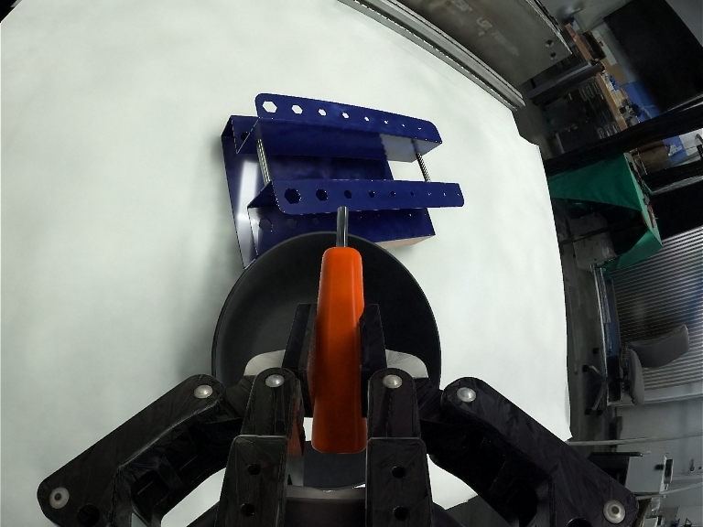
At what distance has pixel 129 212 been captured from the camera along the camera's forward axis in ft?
0.734

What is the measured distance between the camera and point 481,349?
40.3 cm

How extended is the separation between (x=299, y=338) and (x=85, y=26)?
0.371 meters

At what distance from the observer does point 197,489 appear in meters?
0.184

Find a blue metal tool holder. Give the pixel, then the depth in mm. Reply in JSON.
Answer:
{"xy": [278, 152], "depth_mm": 266}

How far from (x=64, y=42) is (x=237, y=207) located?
24.9cm

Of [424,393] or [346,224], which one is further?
[346,224]

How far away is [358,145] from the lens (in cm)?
29.0

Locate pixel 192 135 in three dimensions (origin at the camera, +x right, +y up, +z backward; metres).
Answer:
(-0.135, 0.109, -0.267)

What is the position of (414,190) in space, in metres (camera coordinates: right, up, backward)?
(0.051, 0.059, -0.277)

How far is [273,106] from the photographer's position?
322 millimetres

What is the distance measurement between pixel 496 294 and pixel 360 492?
0.434 m

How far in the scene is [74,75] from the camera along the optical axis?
21.0 centimetres

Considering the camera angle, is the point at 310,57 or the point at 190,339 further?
the point at 310,57

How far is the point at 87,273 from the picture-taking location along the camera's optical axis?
19.6 cm

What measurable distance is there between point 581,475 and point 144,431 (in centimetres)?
9.9

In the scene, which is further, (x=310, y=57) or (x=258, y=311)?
(x=310, y=57)

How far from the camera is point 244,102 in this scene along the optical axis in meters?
0.304
